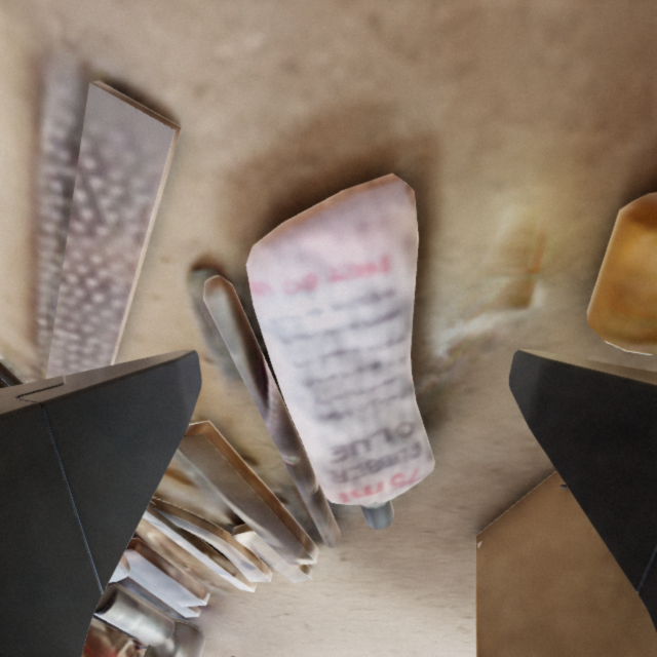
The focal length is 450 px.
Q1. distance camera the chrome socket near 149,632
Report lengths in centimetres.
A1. 35 cm

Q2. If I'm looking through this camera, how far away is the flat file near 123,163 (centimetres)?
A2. 14 cm

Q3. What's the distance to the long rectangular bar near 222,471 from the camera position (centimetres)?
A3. 22 cm

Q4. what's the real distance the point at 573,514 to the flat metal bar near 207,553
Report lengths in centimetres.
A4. 21 cm

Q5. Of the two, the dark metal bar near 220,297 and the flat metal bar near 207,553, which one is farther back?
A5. The flat metal bar

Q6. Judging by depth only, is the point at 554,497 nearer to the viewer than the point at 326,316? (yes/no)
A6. No

